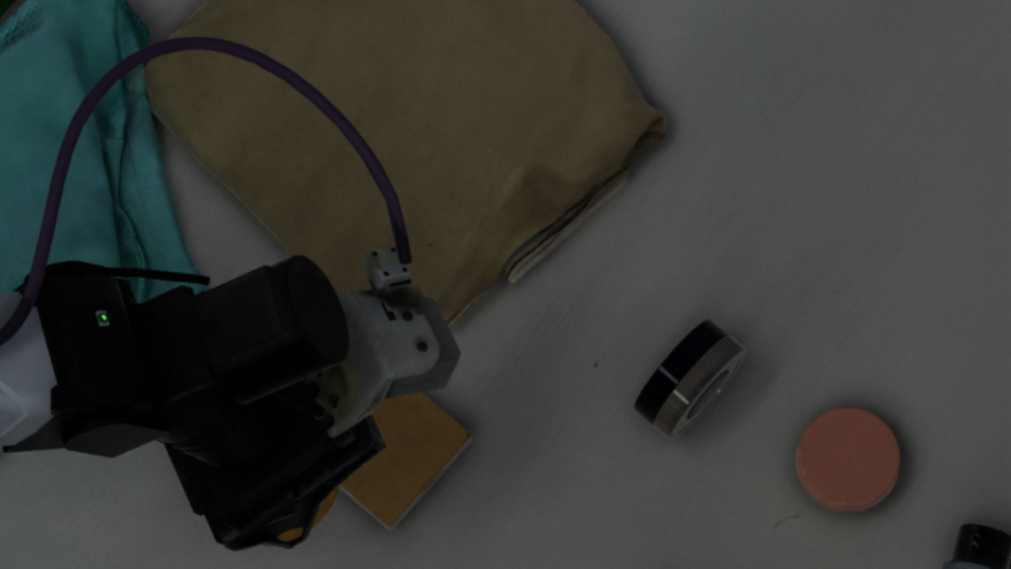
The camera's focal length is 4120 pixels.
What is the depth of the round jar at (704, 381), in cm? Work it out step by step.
Real size ≈ 6.4 cm
Opposite edges: (662, 433), (738, 341)
Apparent size = √((738 - 662)² + (433 - 341)²) = 119 px
Depth = focal length × real size / apparent size = 4120 × 6.4 / 119 = 221.6 cm
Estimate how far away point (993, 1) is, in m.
2.315
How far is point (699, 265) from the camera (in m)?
2.271
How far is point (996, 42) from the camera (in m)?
2.307
